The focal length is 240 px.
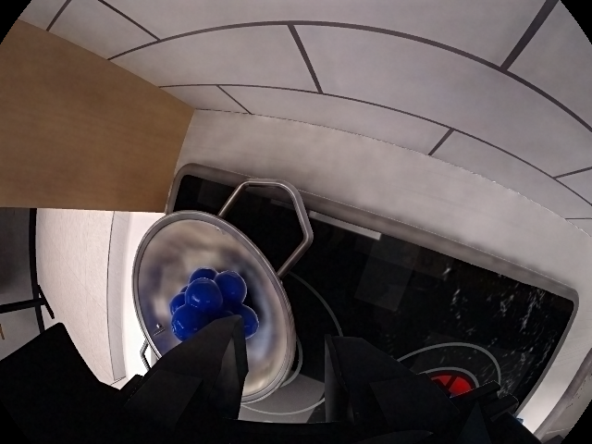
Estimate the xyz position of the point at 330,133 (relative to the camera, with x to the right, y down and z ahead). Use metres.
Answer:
(0.017, -0.044, 0.112)

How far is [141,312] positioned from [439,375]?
6.63 inches

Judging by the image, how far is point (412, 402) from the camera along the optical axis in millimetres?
27

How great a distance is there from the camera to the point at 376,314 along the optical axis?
0.102 meters

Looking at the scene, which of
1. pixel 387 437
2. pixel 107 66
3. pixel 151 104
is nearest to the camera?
pixel 387 437

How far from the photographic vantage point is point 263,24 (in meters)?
0.044

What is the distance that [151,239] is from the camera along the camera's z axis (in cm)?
10.6

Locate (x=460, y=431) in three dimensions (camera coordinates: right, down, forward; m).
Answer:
(0.011, 0.014, 0.009)

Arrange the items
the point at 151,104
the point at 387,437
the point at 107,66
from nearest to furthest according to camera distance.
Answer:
the point at 387,437, the point at 107,66, the point at 151,104

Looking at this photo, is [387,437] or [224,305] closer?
[387,437]

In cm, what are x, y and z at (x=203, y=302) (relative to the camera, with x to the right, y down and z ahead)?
(-4.0, 3.5, 9.4)

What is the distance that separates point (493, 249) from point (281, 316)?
0.110 metres

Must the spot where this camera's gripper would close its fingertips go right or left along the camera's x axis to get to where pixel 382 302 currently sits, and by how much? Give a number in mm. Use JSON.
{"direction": "right", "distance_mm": 43}

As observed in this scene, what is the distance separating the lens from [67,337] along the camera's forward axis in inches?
0.34

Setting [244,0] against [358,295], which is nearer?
[244,0]

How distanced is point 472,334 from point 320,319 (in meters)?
0.080

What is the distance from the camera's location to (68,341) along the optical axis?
0.009 metres

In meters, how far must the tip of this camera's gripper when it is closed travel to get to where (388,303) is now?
0.055

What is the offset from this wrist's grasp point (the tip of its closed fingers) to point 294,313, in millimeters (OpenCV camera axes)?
(2, 4, 43)

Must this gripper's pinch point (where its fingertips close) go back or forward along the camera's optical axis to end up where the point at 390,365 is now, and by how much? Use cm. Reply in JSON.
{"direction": "back", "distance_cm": 2.9}

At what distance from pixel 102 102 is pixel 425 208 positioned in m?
0.163

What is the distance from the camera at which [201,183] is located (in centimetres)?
13.0

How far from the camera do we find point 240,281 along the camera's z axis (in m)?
0.111

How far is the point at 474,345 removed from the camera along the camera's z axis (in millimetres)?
86

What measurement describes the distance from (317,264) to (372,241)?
2.7 centimetres

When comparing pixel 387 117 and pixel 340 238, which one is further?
pixel 340 238

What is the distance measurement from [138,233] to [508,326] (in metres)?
0.247
